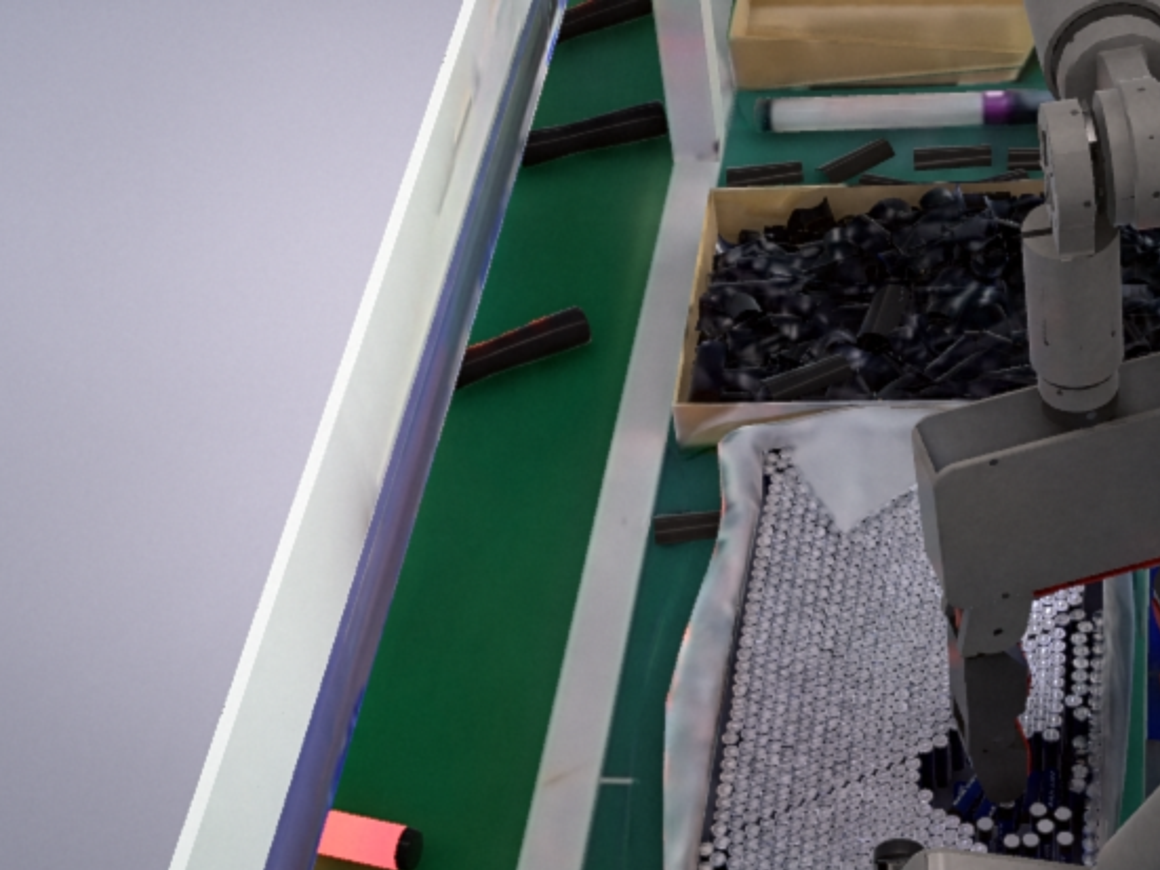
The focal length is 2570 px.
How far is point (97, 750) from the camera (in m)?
0.990
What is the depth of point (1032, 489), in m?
1.370
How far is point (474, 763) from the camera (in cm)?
169.0
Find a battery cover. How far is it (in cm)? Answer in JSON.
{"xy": [952, 152], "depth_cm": 206.1}
